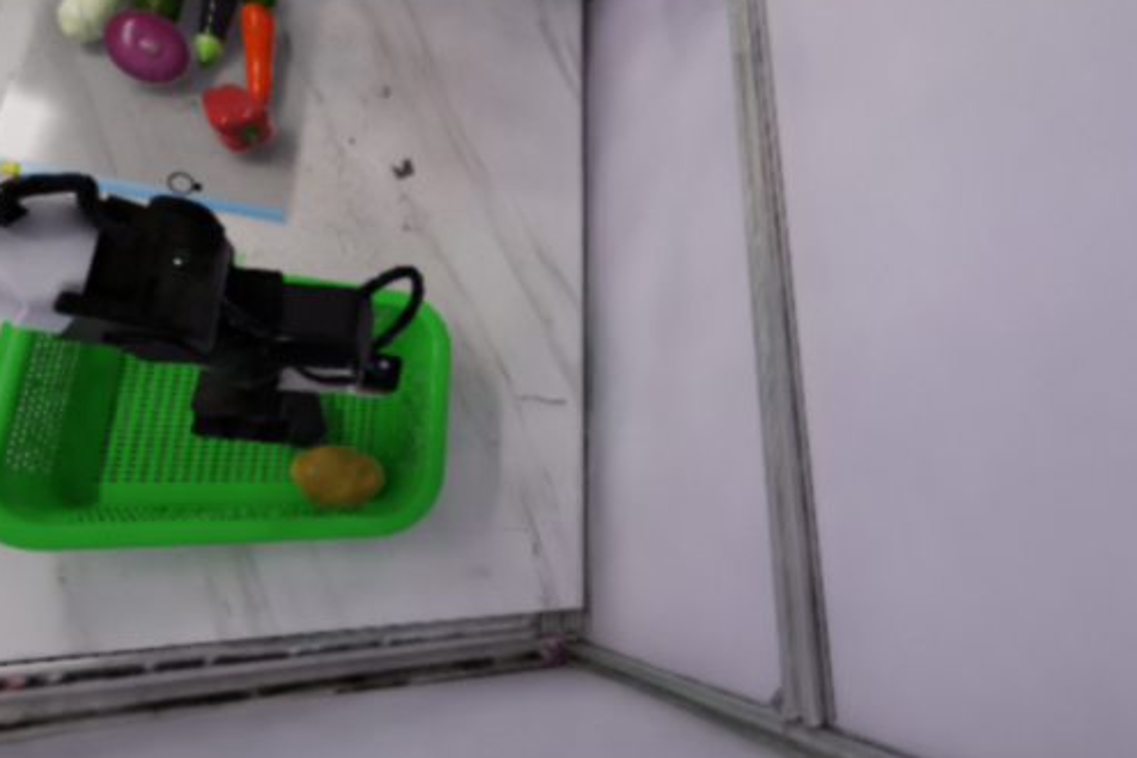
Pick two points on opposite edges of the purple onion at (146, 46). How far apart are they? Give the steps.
Real span ≈ 7.6 cm
Opposite edges: (127, 75), (165, 18)
Apparent span = √((165 - 127)² + (75 - 18)²) = 69 px
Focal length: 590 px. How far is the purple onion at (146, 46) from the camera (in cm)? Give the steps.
Depth = focal length × real span / apparent span = 590 × 7.6 / 69 = 65.0 cm
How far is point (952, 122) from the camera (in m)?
0.422
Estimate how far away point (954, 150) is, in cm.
41.7
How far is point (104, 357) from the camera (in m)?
0.593
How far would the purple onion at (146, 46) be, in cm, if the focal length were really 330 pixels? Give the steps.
Depth = focal length × real span / apparent span = 330 × 7.6 / 69 = 36.3 cm
